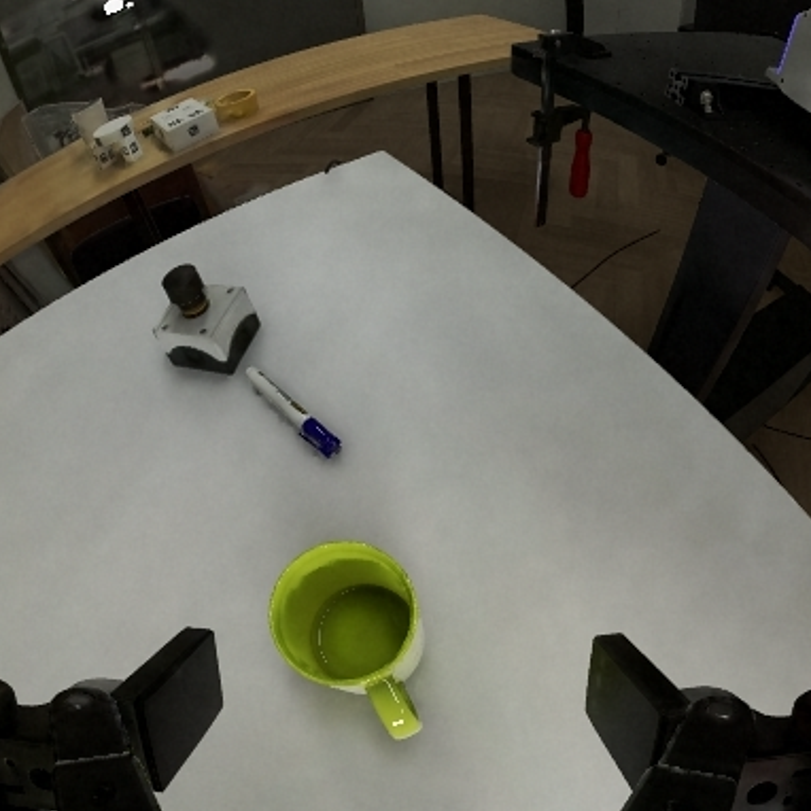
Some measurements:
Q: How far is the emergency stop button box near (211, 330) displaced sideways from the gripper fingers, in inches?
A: left 7.5 in
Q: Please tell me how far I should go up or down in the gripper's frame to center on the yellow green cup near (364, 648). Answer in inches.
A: down 4.1 in
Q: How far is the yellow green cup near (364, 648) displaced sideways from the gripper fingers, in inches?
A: left 1.4 in
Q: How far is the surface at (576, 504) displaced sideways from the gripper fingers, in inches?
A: right 5.1 in
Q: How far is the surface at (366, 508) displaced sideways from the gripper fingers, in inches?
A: left 1.5 in
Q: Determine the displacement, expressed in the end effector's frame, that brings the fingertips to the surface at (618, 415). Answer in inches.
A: right 7.3 in, up 2.4 in, forward 12.7 in
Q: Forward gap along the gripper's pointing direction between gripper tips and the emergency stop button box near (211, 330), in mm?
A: 334 mm
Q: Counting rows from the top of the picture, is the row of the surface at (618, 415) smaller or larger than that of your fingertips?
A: smaller
